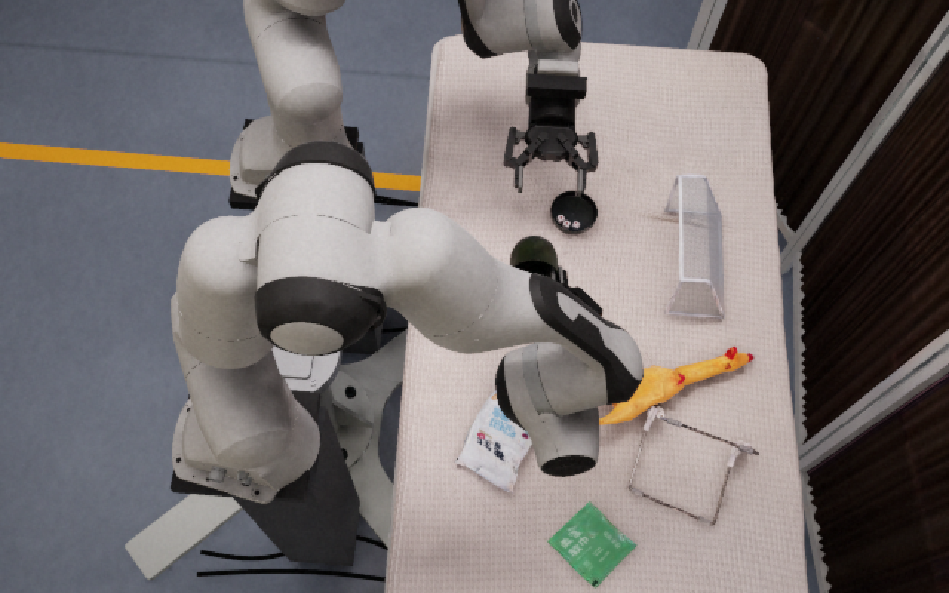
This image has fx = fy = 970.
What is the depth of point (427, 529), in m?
1.475
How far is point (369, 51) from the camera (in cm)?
272.6
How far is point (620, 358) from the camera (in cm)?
114.1
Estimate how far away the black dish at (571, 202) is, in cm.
169.2
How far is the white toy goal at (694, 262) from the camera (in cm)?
160.5
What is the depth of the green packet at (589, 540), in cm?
141.8
